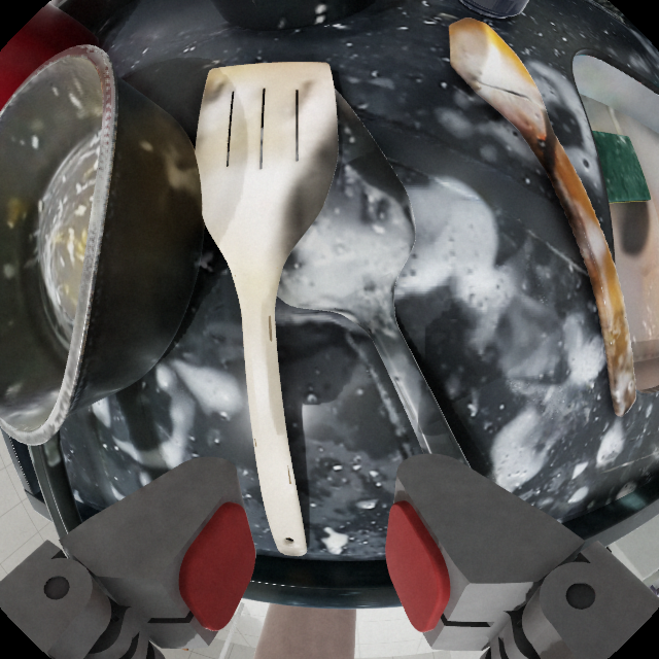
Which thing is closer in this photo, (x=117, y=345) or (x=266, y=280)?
(x=117, y=345)

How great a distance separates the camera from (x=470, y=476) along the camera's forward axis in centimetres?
6.3

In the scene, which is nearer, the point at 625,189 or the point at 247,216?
the point at 247,216

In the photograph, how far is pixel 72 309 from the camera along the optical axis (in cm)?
14.3

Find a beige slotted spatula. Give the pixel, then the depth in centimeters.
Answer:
(266, 211), 11.4 centimeters

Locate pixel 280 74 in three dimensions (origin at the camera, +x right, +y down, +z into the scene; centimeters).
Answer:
(-2.3, -12.1, 10.4)

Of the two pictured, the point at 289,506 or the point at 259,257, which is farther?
the point at 289,506

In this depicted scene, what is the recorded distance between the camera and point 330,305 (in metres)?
0.125

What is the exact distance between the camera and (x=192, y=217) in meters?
0.109

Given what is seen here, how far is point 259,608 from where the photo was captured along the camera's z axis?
3.789 ft

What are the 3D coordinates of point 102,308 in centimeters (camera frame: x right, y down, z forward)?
(-6.8, -0.6, 7.1)

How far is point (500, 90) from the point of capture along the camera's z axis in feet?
0.328

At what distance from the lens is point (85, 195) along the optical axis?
0.132 meters

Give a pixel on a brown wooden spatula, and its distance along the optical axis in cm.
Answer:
[496,80], 10.0 cm

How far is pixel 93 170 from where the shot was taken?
0.424ft

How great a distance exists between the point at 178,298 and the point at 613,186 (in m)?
0.328

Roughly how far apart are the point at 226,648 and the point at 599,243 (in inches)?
77.04

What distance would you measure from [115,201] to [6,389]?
0.145 m
